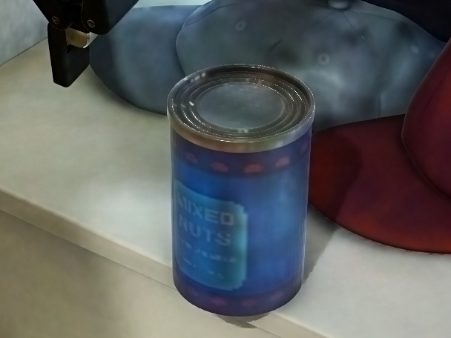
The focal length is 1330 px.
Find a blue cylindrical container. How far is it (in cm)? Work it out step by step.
Pixel: (223, 256)
Edge pixels: (171, 227), (306, 229)
Span in the image = √((306 - 171)² + (229 - 227)²) = 135 px
Real span ≈ 7.2 cm
Distance from the camera = focal length × real span / span in the image = 1330 × 7.2 / 135 = 70.9 cm
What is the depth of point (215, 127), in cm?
66.4
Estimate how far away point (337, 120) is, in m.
0.849
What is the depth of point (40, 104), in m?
0.895
